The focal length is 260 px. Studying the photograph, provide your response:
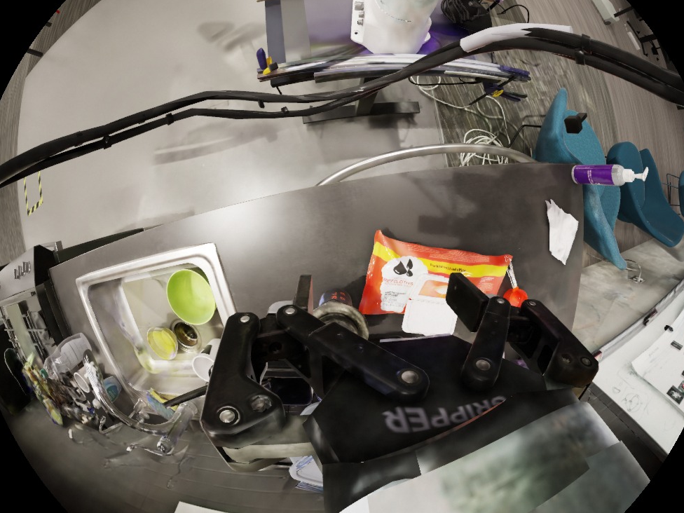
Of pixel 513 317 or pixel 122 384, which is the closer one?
pixel 513 317

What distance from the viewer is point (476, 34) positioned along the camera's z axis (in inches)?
2.38

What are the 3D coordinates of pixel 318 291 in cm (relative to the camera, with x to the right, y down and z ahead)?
(-4.5, 6.8, 49.9)

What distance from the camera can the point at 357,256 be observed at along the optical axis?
1.588ft

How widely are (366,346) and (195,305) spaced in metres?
0.676

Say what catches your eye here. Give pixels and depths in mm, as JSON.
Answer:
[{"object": "tap spout", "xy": [92, 372], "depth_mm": 357}, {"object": "dark cylindrical container", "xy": [336, 305], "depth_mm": 378}, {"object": "curved metal bar", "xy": [333, 177], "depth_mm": 522}, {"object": "purple pump bottle", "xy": [599, 172], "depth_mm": 350}]

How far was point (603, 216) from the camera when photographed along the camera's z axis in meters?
0.537

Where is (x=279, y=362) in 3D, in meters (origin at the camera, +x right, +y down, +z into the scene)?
(-0.113, 0.190, 0.433)

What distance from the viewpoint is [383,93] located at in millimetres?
1171

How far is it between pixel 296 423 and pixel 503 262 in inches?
19.81

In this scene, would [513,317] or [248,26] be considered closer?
[513,317]

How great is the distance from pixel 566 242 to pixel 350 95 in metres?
0.659

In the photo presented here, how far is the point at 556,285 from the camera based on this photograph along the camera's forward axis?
0.511 m

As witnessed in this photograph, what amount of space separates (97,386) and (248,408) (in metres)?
0.652

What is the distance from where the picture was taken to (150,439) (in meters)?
0.544

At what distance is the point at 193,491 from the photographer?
0.390 metres

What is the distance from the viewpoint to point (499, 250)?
1.594 ft

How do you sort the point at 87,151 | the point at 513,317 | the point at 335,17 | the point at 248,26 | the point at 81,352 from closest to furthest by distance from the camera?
1. the point at 87,151
2. the point at 513,317
3. the point at 335,17
4. the point at 81,352
5. the point at 248,26
